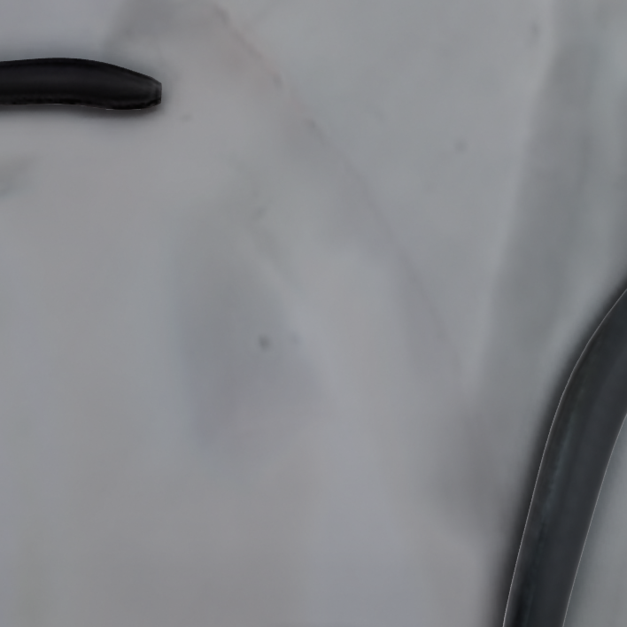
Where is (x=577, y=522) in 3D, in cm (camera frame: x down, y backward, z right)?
(1.8, -10.1, 2.3)

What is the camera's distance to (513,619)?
0.103m

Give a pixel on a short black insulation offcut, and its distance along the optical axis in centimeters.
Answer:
[108,90], 10.6 centimeters

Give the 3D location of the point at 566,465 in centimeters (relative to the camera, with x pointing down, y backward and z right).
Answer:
(1.3, -10.1, 2.2)

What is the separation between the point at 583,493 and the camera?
101 millimetres

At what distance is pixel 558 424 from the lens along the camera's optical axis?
4.03 inches

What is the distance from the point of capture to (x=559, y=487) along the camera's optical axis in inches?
3.98

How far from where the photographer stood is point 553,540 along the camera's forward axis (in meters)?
0.101

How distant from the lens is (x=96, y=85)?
4.17 inches

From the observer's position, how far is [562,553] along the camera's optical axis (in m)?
0.101

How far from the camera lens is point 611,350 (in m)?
0.101
